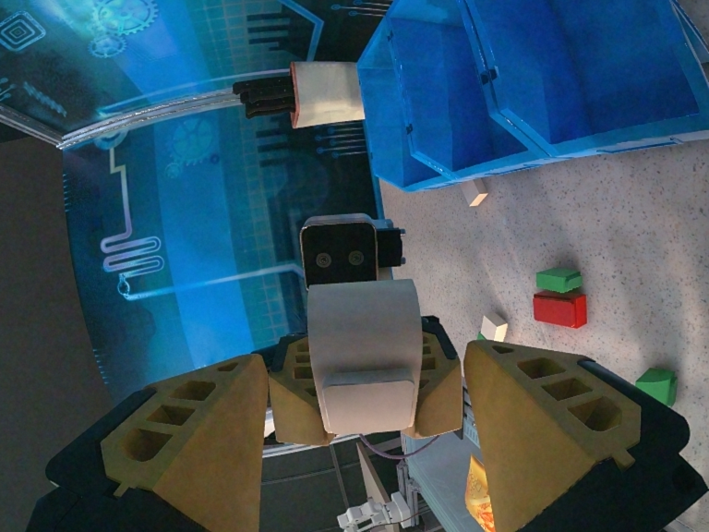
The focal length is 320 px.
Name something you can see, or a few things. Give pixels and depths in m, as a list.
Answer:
- small green toy brick [547,278]: 0.280 m
- small beige toy brick [491,321]: 0.401 m
- blue container [435,52]: 0.329 m

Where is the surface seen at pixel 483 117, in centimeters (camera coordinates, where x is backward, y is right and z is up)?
(-35.3, 16.6, 19.0)

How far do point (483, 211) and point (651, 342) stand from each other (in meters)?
0.283

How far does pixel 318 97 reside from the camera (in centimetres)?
55.1

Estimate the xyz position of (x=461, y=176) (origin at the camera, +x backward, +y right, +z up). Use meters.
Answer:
(-0.352, 0.127, 0.106)

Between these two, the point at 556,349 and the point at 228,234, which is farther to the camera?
the point at 228,234

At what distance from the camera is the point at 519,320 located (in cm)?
37.5

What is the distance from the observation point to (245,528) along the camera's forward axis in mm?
59

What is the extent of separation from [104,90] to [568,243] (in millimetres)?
948

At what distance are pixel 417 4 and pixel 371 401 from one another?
1.351ft

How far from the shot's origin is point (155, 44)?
43.5 cm

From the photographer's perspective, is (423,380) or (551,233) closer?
(423,380)

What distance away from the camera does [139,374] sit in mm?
759

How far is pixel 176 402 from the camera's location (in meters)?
0.060

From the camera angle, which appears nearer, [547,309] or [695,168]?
[695,168]

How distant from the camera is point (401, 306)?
0.088m

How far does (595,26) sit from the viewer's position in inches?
6.41

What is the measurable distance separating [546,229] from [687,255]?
168 millimetres
